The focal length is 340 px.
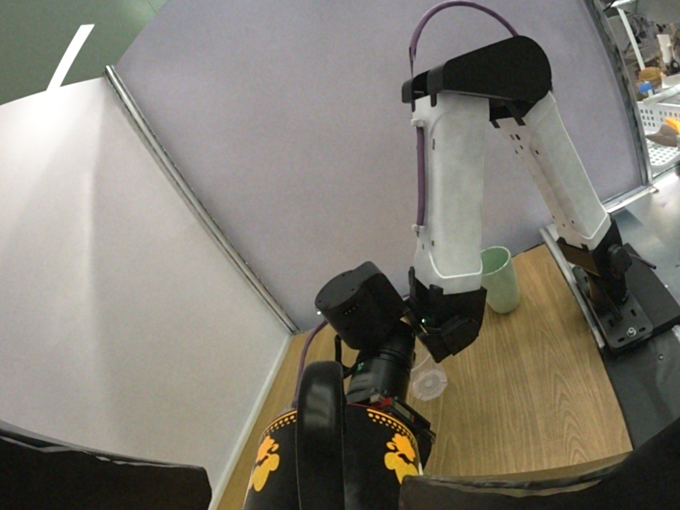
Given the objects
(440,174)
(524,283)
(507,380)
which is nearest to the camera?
(440,174)

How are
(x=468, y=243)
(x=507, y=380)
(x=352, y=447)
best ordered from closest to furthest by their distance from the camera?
(x=352, y=447) < (x=468, y=243) < (x=507, y=380)

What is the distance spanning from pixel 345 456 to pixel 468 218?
229mm

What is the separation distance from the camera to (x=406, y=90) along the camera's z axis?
0.300 meters

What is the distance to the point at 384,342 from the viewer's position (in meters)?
0.319

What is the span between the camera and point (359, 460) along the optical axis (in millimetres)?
140

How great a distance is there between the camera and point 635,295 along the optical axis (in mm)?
372

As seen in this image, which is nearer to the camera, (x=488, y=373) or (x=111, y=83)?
(x=488, y=373)

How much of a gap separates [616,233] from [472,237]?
0.760ft

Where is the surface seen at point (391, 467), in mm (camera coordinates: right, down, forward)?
(25, 103, 142)

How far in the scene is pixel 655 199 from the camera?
0.498m

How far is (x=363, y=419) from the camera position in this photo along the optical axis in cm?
16.9

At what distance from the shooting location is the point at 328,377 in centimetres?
12.3

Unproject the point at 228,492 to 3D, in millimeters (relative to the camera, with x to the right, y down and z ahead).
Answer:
(-225, 478, 541)

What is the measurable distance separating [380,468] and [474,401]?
0.383 metres

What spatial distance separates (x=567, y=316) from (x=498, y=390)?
0.561 feet

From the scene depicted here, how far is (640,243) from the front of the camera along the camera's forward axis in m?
0.456

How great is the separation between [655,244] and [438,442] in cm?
52.0

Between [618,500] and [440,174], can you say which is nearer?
[618,500]

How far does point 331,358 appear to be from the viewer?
759 millimetres

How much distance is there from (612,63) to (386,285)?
0.668 metres

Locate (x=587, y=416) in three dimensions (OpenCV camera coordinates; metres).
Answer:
(0.315, 0.204, 0.316)

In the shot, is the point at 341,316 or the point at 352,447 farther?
the point at 341,316
